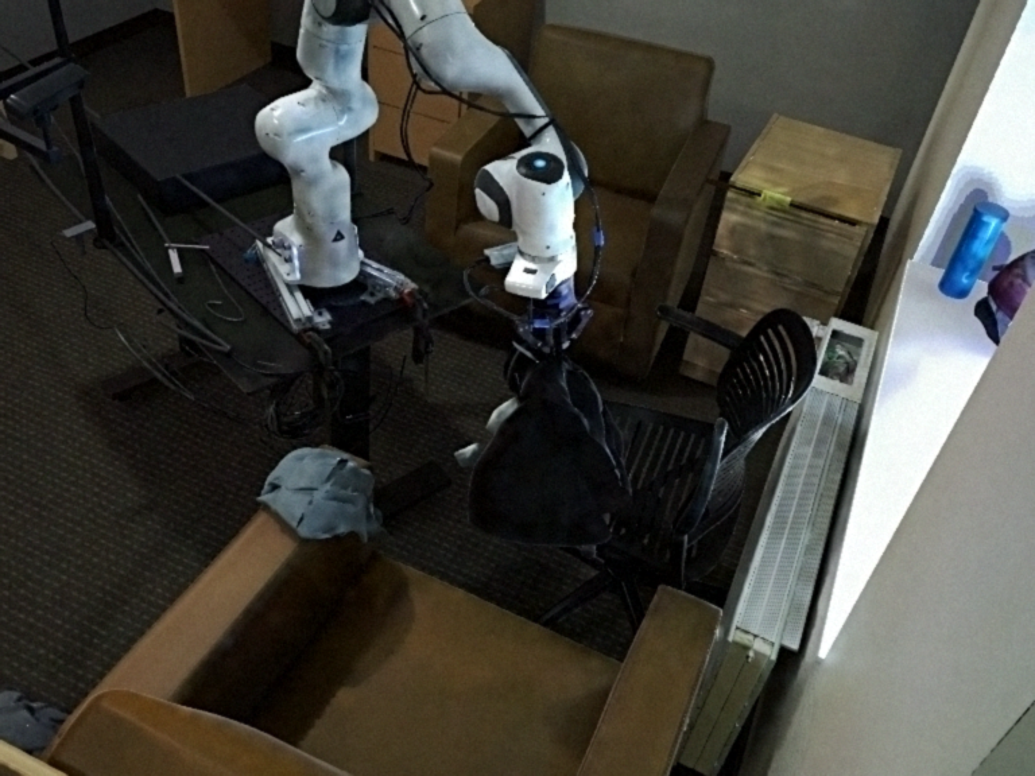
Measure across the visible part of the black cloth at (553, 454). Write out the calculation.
Real span ≈ 30.4 cm
Opposite edges: (508, 541), (591, 381)
Span in pixels = √((591 - 508)² + (541 - 381)²) = 180 px
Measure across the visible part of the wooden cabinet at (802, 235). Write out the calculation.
Real span ≈ 40.6 cm
Opposite edges: (722, 208), (863, 257)
Span in pixels = √((863 - 722)² + (257 - 208)²) = 149 px
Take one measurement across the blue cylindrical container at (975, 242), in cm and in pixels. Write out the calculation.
Real span ≈ 22.7 cm
Opposite edges: (949, 296), (995, 203)
Span in pixels = √((995 - 949)² + (296 - 203)²) = 104 px
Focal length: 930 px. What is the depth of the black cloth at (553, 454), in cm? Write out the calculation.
Depth = focal length × real span / span in pixels = 930 × 30.4 / 180 = 157.1 cm
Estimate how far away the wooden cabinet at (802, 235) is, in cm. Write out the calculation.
Depth = focal length × real span / span in pixels = 930 × 40.6 / 149 = 253.4 cm
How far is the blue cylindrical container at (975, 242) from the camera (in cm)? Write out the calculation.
Depth = focal length × real span / span in pixels = 930 × 22.7 / 104 = 203.0 cm
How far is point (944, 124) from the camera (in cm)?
284.7
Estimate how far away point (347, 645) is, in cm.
169.8
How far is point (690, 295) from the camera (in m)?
3.431
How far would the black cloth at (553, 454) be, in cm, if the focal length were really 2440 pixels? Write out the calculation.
Depth = focal length × real span / span in pixels = 2440 × 30.4 / 180 = 412.1 cm
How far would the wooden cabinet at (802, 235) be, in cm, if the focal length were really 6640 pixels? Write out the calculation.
Depth = focal length × real span / span in pixels = 6640 × 40.6 / 149 = 1809.3 cm
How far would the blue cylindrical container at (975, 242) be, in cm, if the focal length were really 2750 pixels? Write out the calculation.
Depth = focal length × real span / span in pixels = 2750 × 22.7 / 104 = 600.2 cm
